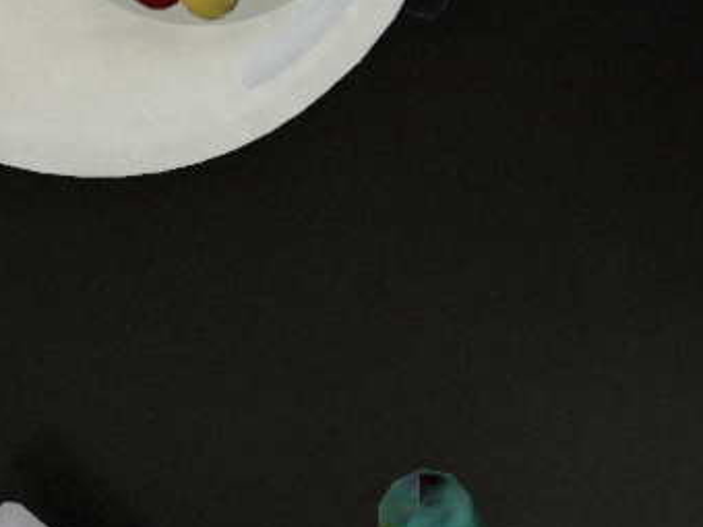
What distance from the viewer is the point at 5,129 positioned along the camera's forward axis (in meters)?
0.146

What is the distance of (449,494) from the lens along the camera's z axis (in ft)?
0.342

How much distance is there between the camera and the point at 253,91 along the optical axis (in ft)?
0.491

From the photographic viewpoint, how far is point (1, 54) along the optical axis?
0.162 m

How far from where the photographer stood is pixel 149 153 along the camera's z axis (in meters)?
0.143

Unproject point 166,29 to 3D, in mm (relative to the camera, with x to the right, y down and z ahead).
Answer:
(-20, -25, 188)

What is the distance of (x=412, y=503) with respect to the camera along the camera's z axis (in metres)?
0.104

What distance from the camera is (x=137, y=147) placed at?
0.473ft

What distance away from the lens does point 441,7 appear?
0.505 feet

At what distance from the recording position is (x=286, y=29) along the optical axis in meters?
0.157
